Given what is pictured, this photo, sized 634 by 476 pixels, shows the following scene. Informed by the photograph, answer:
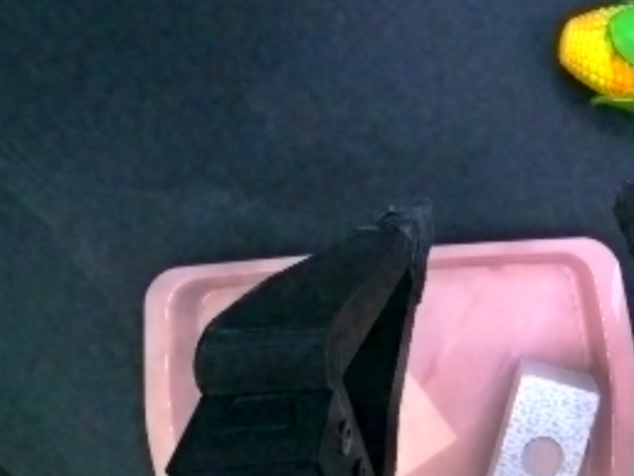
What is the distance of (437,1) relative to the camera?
22.4 centimetres

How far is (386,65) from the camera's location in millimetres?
236

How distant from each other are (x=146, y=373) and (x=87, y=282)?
54 millimetres

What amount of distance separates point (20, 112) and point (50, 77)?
0.071 ft

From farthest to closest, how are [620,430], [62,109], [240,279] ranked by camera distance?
[62,109], [240,279], [620,430]

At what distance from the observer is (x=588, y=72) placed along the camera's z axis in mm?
177

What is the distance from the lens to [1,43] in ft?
0.979

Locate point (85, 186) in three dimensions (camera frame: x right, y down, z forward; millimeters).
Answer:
(-96, -27, 293)

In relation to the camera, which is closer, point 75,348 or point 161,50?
point 161,50

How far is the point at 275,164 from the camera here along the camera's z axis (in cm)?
26.0

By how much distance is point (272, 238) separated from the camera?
0.869 feet

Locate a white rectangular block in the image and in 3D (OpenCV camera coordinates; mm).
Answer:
(541, 398), at (99, 71, 205)

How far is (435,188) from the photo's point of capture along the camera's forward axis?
23.4cm

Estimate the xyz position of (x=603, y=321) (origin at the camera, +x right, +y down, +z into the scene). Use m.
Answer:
(0.129, 0.040, 0.201)

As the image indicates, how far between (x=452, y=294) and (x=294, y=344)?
0.169m

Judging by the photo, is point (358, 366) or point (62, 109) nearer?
point (358, 366)

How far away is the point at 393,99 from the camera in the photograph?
0.237 m

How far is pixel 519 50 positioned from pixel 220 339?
0.195m
